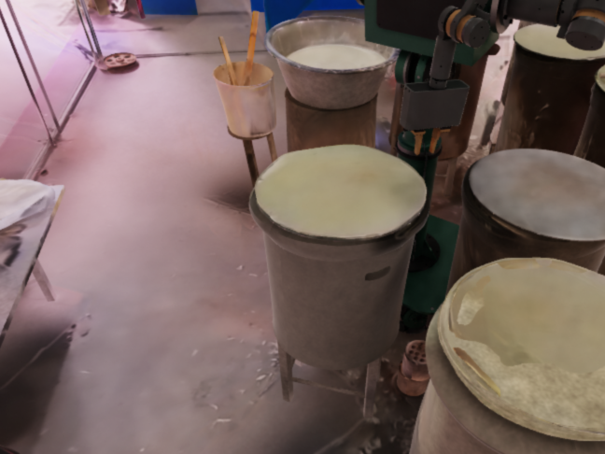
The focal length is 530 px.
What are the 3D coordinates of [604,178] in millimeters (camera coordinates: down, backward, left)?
(-119, -1284, -746)

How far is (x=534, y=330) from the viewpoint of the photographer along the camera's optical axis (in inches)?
35.59

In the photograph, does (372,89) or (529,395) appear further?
(372,89)

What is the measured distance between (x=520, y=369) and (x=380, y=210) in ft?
1.55

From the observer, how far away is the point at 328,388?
1.64 m

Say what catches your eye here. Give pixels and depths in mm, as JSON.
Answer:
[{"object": "pale yellow disc", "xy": [344, 187], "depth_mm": 1247}, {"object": "grey round disc", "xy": [539, 187], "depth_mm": 1239}, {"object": "cylindrical drum", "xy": [333, 290], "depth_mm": 1235}]

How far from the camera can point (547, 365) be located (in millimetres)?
843

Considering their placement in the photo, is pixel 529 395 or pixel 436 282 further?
pixel 436 282

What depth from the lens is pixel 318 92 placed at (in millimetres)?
2215

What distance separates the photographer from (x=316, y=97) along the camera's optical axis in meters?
2.24

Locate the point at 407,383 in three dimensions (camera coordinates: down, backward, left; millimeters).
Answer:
(514, -1686, -346)

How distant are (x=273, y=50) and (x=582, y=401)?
180.9cm

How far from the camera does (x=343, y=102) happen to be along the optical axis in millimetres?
2245

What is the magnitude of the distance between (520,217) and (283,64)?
1366 mm

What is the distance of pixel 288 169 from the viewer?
1.33 m

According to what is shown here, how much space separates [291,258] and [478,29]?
60.2 cm

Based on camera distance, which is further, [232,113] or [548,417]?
[232,113]

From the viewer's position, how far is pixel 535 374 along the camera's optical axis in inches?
32.64
